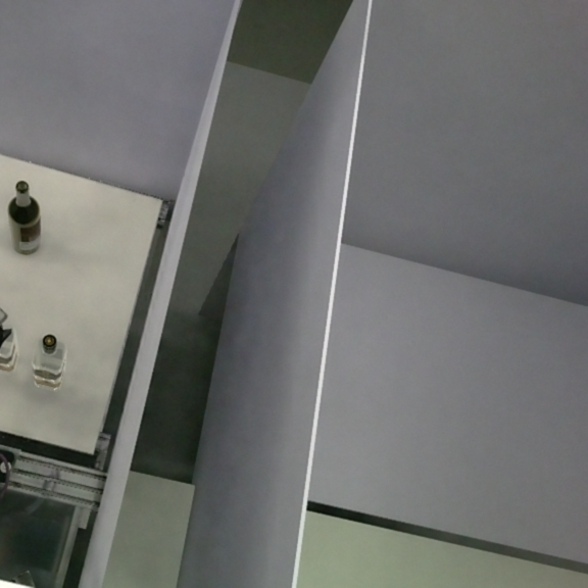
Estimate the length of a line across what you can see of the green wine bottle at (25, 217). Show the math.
True size ≈ 7.4 cm
Edge pixels: (8, 217), (40, 217)
Size in pixels = 40 - 8 = 32 px
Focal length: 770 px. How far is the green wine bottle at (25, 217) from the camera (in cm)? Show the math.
Distance = focal length * true size / size in pixels = 770 * 7.4 / 32 = 178.1 cm
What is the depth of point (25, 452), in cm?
177.4
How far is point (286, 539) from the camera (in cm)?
94.1
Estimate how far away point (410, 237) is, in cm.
202.8
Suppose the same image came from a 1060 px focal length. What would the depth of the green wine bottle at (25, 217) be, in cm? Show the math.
Distance = focal length * true size / size in pixels = 1060 * 7.4 / 32 = 245.1 cm
